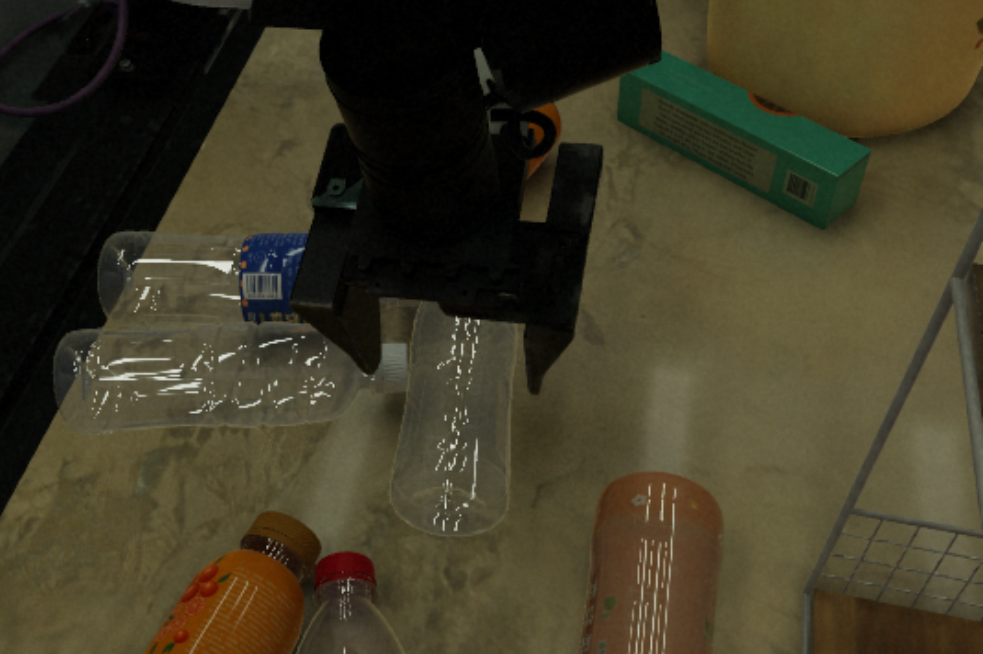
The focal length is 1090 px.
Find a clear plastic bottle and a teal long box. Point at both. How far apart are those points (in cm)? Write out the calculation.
Clear plastic bottle: at (445, 467), depth ≈ 56.7 cm
Teal long box: at (814, 155), depth ≈ 73.4 cm
Gap across the image ≈ 31.9 cm
Depth gap = 73.4 - 56.7 = 16.7 cm
Total distance = √(gap across the image² + depth gap²) = √(31.9² + 16.7²) = 36.0 cm
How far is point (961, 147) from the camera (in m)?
0.802
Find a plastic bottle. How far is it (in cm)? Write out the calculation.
Position in the image: (664, 515)
Opposite edges: (590, 559), (719, 573)
Apparent size = √((719 - 590)² + (573 - 559)²) = 130 px
Actual size ≈ 6.3 cm
Distance from the camera = focal length × actual size / apparent size = 1090 × 6.3 / 130 = 52.8 cm
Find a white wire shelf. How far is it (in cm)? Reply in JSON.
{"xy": [908, 625], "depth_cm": 53.9}
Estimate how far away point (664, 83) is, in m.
0.803
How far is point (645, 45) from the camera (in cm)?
40.4
